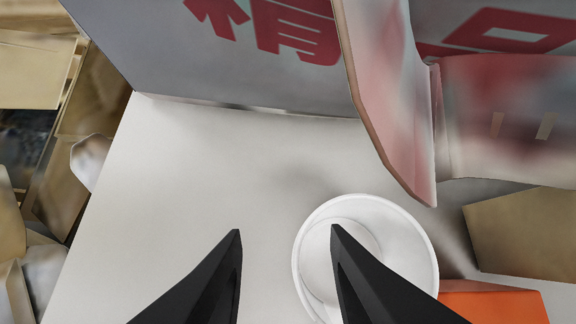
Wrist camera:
1. How far off is the point at (25, 237) from whoever took this picture (millimeters)? Answer in JSON.
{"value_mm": 496}
2. How much more remote from the camera is the point at (141, 264) than the point at (415, 273) (millimeters)? Answer in JSON.
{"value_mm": 43}
3. The point at (392, 98) — depth (millimeters)? Answer in JSON.
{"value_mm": 34}
